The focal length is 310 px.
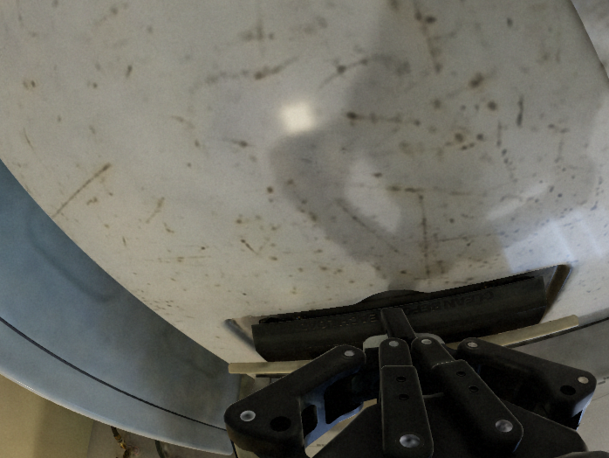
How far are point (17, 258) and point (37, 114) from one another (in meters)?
0.157

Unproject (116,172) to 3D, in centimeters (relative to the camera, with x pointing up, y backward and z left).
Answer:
(2.3, -11.0, 7.6)

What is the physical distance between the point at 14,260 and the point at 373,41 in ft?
0.887

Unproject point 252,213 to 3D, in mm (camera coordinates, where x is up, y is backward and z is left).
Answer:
(6, -123, 21)

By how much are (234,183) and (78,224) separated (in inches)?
3.78

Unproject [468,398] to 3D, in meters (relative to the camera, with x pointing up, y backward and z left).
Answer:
(-0.047, -0.069, -0.045)

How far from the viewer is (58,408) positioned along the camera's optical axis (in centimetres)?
66.2

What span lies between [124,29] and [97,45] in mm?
12

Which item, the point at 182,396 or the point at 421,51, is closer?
the point at 421,51

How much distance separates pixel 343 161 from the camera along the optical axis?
102 millimetres

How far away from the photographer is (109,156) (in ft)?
0.341

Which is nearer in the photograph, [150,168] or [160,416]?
[150,168]

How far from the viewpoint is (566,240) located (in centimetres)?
11.8

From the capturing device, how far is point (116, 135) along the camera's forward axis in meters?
0.097

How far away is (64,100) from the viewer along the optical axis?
8.5 cm

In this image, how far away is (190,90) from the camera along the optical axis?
86 millimetres

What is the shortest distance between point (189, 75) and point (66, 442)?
1171 mm

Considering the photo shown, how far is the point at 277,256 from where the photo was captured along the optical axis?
0.141 metres

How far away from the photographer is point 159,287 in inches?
6.75

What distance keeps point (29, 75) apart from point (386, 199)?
0.147 metres

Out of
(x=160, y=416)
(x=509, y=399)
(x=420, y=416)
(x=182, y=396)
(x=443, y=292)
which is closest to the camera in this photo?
(x=420, y=416)

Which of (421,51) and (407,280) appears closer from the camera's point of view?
(421,51)

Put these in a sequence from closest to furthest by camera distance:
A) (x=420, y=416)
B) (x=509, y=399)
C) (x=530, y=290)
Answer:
1. (x=420, y=416)
2. (x=509, y=399)
3. (x=530, y=290)
